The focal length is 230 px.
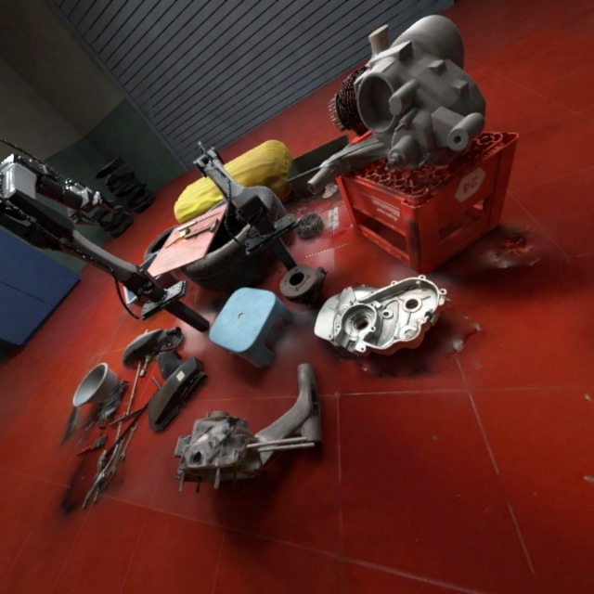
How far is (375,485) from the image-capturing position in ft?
1.574

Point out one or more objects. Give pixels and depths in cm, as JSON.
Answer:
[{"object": "grey scooter engine", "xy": [399, 108], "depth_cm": 48.3}, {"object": "red bottle crate", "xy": [487, 166], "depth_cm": 53.7}, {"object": "silver crankcase cover", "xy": [384, 311], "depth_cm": 64.2}, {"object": "blue plastic stool", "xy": [225, 334], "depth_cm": 77.9}]

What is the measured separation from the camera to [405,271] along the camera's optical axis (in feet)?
2.446

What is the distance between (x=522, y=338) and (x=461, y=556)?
431 mm

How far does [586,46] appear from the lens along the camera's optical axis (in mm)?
969

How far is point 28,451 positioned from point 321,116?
3080 millimetres

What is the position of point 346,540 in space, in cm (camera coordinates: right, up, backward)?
(9.9, -48.6, -45.3)

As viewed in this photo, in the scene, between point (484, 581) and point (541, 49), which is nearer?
point (484, 581)

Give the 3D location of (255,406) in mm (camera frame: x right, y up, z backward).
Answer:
(-130, -343, -715)

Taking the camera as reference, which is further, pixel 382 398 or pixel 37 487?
pixel 37 487

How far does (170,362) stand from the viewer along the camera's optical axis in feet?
3.093

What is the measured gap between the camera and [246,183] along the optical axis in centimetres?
135.6

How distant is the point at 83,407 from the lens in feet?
3.789

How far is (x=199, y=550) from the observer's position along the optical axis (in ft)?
1.837

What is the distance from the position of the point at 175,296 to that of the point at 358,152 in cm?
79.9

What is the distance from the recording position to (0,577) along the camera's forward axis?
31.01 inches

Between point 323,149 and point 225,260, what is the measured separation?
97.2cm
